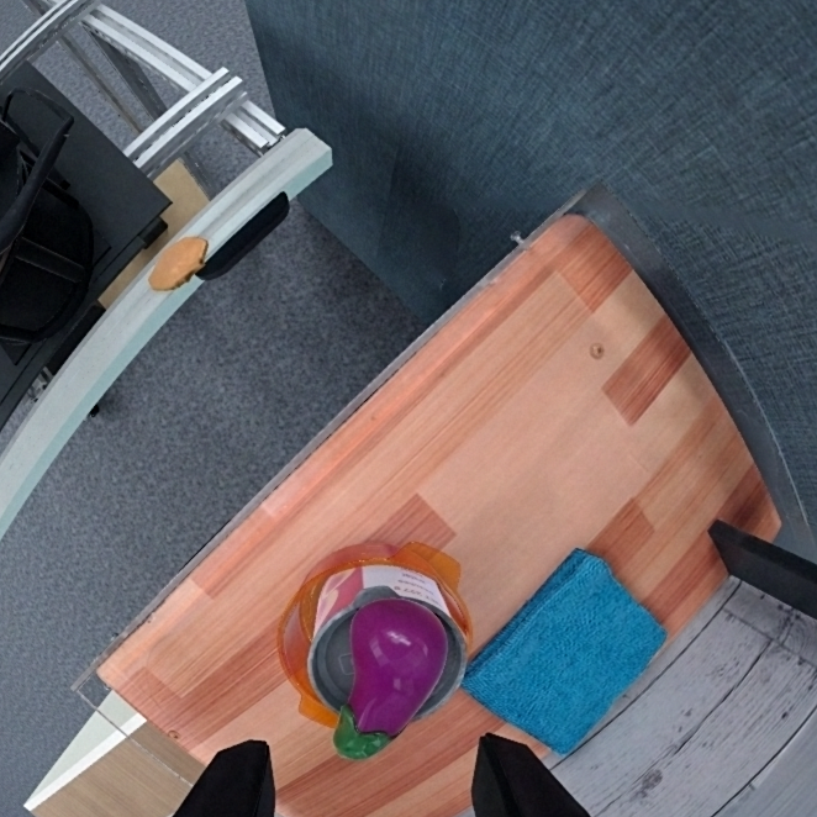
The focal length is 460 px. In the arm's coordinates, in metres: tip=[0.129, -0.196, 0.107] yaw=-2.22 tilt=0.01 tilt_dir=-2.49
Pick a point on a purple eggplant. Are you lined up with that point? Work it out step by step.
Purple eggplant: pixel (394, 676)
Where the gripper would land: (368, 662)
Error right in the image ≈ 0.009 m
Error up in the image ≈ -0.003 m
Image right, in the arm's axes = (cos(yaw), sin(yaw)) = (cos(-2.22), sin(-2.22)) = (-0.605, -0.797)
Image up, in the arm's axes = (-sin(yaw), cos(yaw)) = (0.797, -0.605)
Move = error right × image right + error up × image up = 0.009 × (-0.605, -0.797) + (-0.003) × (0.797, -0.605) = (-0.008, -0.005) m
Target = tip + move = (0.129, -0.196) + (-0.008, -0.005) = (0.121, -0.201) m
Distance to move = √((-0.008)² + (-0.005)²) = 0.009 m
Lined up (within 0.02 m)? 0.009 < 0.02, so yes
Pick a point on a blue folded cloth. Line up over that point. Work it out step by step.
Blue folded cloth: pixel (522, 685)
Where the gripper would land: (368, 662)
Error right in the image ≈ 0.092 m
Error up in the image ≈ -0.066 m
Image right, in the arm's axes = (cos(yaw), sin(yaw)) = (cos(-2.22), sin(-2.22)) = (-0.605, -0.797)
Image up, in the arm's axes = (-sin(yaw), cos(yaw)) = (0.797, -0.605)
Move = error right × image right + error up × image up = 0.092 × (-0.605, -0.797) + (-0.066) × (0.797, -0.605) = (-0.108, -0.033) m
Target = tip + move = (0.129, -0.196) + (-0.108, -0.033) = (0.021, -0.229) m
Distance to move = √((-0.108)² + (-0.033)²) = 0.113 m
Already lined up (within 0.02 m)? 0.113 ≥ 0.02, so no
